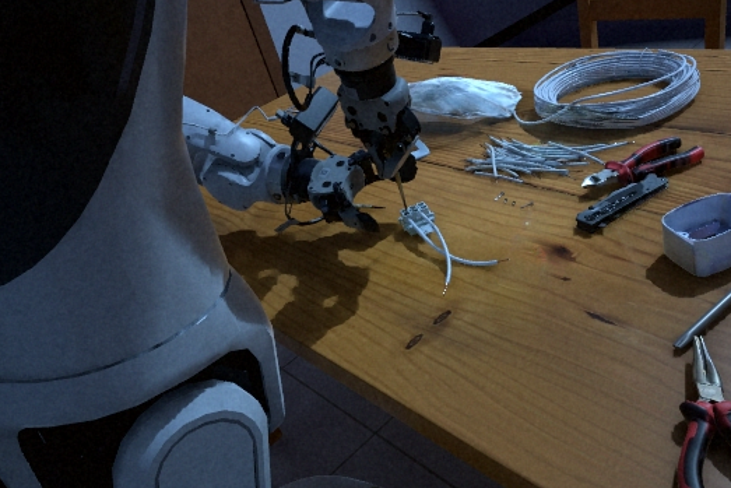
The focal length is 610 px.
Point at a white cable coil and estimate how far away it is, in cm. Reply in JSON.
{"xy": [603, 70], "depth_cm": 104.2}
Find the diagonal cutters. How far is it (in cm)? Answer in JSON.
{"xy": [617, 169], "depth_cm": 76.7}
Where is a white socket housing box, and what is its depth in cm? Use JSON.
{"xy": [691, 253], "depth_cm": 58.5}
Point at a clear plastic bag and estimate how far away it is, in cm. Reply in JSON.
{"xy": [446, 92], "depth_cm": 98.8}
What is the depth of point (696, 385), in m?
0.470
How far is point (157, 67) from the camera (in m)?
0.402
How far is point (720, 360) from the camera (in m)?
0.507
